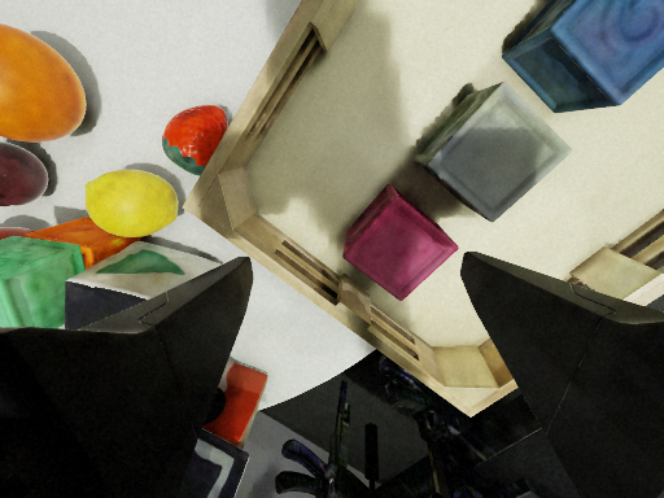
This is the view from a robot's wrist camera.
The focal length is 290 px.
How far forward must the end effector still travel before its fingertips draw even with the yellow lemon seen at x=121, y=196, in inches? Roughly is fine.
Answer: 4 inches
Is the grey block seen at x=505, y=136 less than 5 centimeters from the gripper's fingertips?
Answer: Nope
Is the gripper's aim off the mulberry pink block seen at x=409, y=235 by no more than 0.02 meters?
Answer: Nope
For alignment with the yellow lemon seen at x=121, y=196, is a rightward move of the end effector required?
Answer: Nope
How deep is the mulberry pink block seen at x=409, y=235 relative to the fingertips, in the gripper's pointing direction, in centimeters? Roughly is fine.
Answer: 7 centimeters
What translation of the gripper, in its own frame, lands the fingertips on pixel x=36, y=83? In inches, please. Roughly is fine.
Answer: Left by 8 inches, up by 3 inches and forward by 4 inches
